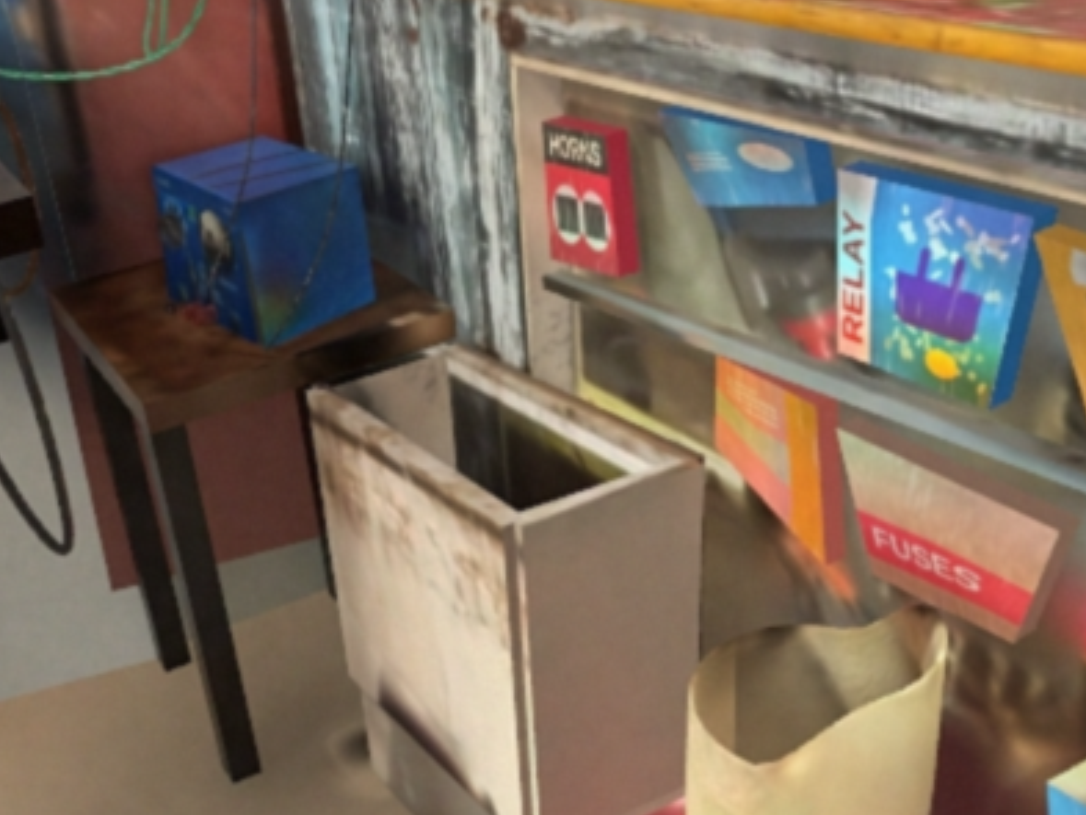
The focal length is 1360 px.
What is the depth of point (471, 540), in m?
1.040
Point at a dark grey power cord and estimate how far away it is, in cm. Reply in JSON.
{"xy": [59, 471], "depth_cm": 97.1}
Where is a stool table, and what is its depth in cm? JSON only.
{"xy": [145, 377], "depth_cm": 123.8}
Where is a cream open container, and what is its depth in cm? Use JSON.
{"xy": [761, 785], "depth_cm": 84.9}
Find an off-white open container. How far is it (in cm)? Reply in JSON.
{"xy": [570, 562], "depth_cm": 102.1}
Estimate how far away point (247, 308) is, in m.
1.266
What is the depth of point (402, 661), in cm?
126.1
